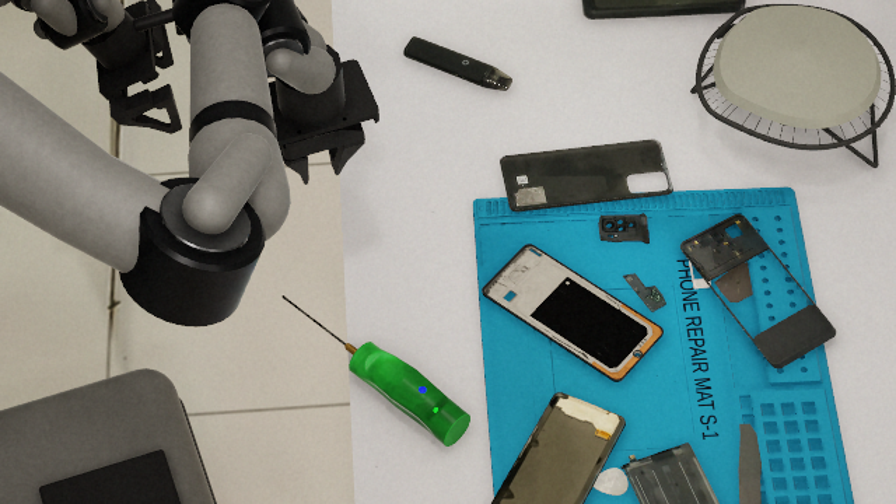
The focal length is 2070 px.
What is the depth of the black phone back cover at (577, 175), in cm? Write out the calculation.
True size ≈ 15.4 cm
Opposite edges: (504, 184), (666, 166)
Size in the image = √((666 - 504)² + (184 - 166)²) = 163 px
Depth = focal length · true size / size in the image = 2070 · 15.4 / 163 = 195.6 cm
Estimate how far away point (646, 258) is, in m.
1.89
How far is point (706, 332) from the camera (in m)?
1.84
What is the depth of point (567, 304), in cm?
185.5
